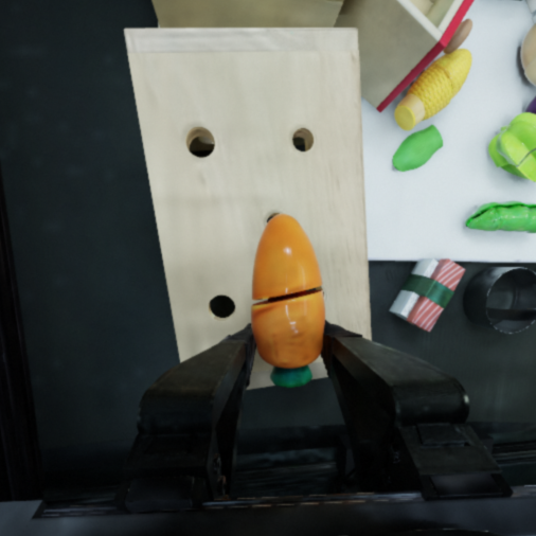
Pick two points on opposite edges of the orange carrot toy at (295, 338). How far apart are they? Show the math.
Actual span ≈ 3.1 cm
Edges: (255, 338), (323, 338)
Span in pixels = 323 - 255 = 68 px
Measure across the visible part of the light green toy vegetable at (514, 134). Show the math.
Actual span ≈ 3.5 cm
Edges: (507, 125), (529, 151)
Span in pixels = √((529 - 507)² + (151 - 125)²) = 34 px
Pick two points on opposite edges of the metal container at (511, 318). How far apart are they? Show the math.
Actual span ≈ 7.6 cm
Edges: (517, 266), (517, 332)
Span in pixels = 332 - 266 = 66 px
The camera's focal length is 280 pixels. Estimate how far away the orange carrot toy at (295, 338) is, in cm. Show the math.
Depth = focal length · actual span / span in pixels = 280 · 3.1 / 68 = 12.8 cm
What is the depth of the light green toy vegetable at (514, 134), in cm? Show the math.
Depth = focal length · actual span / span in pixels = 280 · 3.5 / 34 = 28.8 cm
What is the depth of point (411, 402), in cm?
7.4
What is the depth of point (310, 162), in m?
0.168
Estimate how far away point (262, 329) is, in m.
0.123
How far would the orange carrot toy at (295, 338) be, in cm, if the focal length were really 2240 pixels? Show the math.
Depth = focal length · actual span / span in pixels = 2240 · 3.1 / 68 = 102.1 cm
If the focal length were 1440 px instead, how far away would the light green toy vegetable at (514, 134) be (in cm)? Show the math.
Depth = focal length · actual span / span in pixels = 1440 · 3.5 / 34 = 148.2 cm
